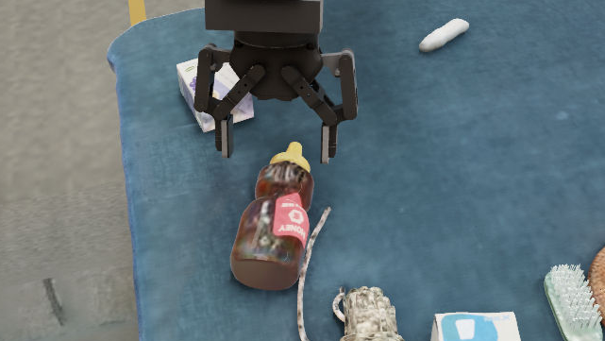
The brown squeeze bottle at pixel column 275, row 208 width (cm)? 7
From this vantage point, how far off is the white cylinder at pixel column 452, row 31 (cm)? 96
Guess how far the brown squeeze bottle at pixel column 275, row 208 is from the lens. Give it in cm. 72
